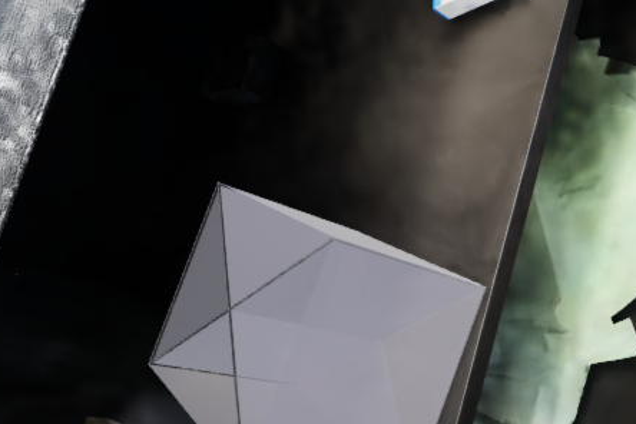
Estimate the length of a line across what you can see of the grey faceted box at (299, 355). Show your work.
Real span ≈ 21.6 cm
Edge pixels: (169, 308), (442, 407)
Span in pixels = sqrt((442 - 169)^2 + (407 - 308)^2) = 290 px
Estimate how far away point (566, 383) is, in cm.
70.5
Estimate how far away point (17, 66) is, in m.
0.222
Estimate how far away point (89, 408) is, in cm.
40.1
